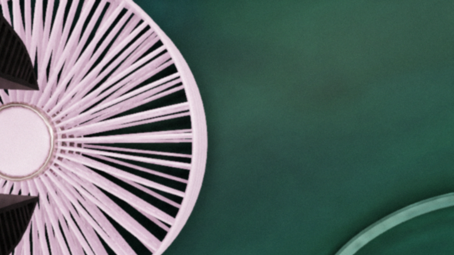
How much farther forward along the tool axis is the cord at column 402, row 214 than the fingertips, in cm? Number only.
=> 3.7
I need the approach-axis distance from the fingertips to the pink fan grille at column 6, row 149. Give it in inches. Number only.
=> 0.2
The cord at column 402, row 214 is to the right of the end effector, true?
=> Yes
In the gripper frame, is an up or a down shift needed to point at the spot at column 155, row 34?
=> up
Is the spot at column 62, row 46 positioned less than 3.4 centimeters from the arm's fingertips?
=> No
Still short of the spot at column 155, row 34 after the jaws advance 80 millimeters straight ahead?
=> No
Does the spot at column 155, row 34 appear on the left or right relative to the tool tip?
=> right
